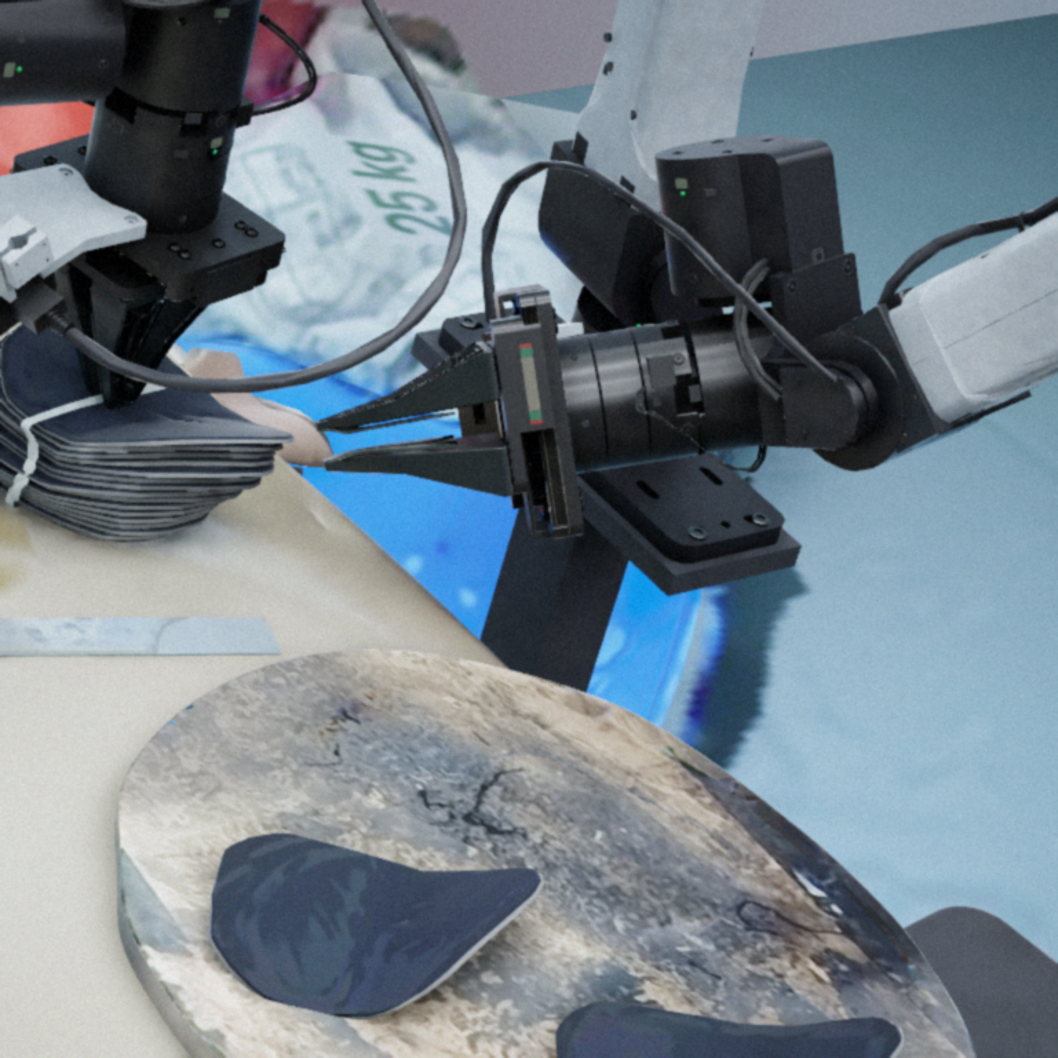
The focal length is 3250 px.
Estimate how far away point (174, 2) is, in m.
1.224
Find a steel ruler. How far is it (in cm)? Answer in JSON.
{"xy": [145, 638], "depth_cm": 134.1}
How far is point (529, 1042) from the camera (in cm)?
117.6
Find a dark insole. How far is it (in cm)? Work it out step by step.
Pixel: (374, 942)
Edge pixels: (209, 910), (479, 949)
Size in the image = sqrt((479 - 209)**2 + (949 - 910)**2) = 273 px
Physical size ~ 9.9 cm
Distance from the camera = focal length * physical size / size in the image = 3250 * 9.9 / 273 = 117.9 cm
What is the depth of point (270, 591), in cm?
139.3
